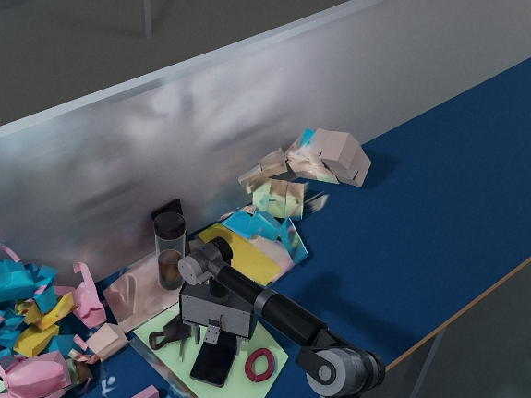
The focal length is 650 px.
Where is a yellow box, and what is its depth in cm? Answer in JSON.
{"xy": [35, 338], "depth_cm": 132.1}
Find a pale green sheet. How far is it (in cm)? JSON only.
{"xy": [238, 389], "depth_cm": 137.6}
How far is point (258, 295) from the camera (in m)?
1.069
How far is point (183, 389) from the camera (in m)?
1.372
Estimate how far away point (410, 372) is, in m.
1.871
